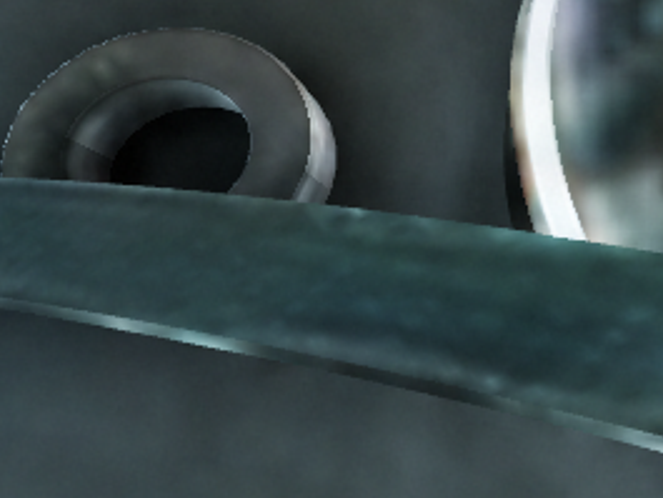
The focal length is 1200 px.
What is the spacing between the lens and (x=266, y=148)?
11.4 centimetres

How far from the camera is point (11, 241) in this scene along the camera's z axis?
9.8 centimetres

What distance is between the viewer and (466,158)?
0.425 ft

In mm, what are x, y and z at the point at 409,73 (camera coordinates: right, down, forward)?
(8, -19, 131)

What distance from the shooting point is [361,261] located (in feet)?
0.280

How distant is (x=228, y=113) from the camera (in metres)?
0.128

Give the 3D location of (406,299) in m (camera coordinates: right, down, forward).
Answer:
(0.005, 0.003, 0.082)

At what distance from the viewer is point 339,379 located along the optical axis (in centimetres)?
12.2

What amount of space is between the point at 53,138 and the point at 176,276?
0.099ft

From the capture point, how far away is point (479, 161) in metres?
0.130

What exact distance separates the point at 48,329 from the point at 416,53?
0.161 ft

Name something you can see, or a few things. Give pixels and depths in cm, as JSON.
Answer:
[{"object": "long flat strip", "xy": [384, 286], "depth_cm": 8.3}, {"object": "dark grey ring", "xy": [288, 118], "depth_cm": 11.5}]

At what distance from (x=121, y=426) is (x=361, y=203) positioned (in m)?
0.034

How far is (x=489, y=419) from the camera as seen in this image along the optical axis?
0.403 feet
